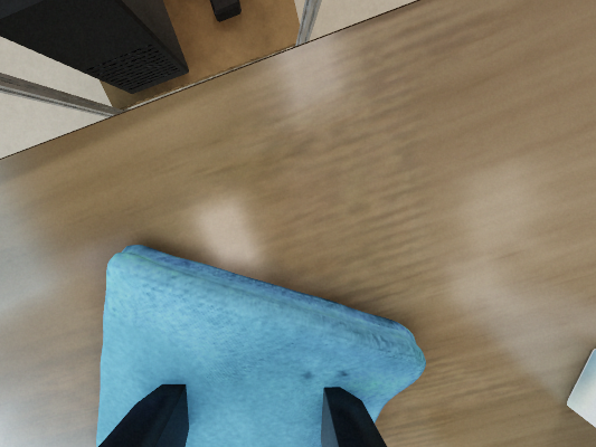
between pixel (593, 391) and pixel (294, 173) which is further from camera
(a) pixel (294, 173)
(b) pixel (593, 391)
(b)
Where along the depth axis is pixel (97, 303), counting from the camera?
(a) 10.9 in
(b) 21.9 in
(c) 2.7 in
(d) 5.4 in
(c)
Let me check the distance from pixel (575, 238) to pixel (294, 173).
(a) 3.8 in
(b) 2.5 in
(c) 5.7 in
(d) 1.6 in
(a)
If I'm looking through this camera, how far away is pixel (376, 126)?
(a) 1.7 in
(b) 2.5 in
(b)
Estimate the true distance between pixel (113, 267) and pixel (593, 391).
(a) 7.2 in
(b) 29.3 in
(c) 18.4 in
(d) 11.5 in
(a)
